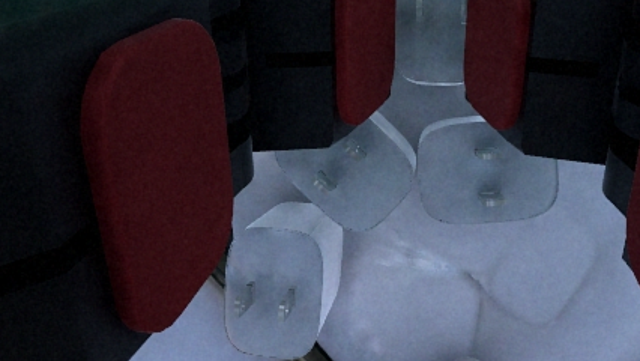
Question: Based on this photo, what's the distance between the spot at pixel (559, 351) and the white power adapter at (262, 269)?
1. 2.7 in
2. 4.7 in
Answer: 2

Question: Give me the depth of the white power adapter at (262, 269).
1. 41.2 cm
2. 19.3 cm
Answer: 2

